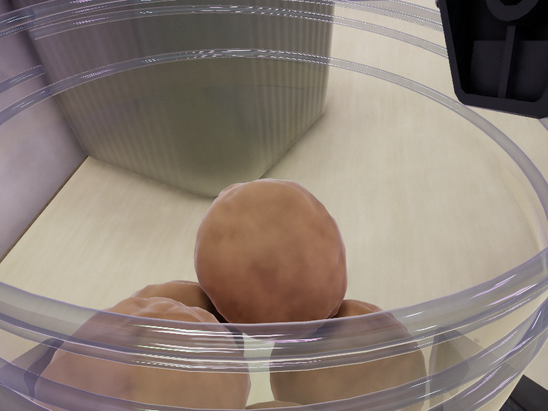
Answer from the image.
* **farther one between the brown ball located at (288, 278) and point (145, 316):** the brown ball located at (288, 278)
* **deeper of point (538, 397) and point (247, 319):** point (247, 319)
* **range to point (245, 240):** 3.5 in
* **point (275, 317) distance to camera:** 3.5 in
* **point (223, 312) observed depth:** 3.7 in
